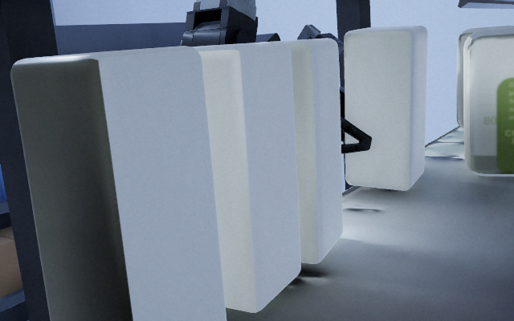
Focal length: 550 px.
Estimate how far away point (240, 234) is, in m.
0.329
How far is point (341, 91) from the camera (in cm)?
65.7
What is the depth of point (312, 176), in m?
0.392
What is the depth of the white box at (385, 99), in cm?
56.7
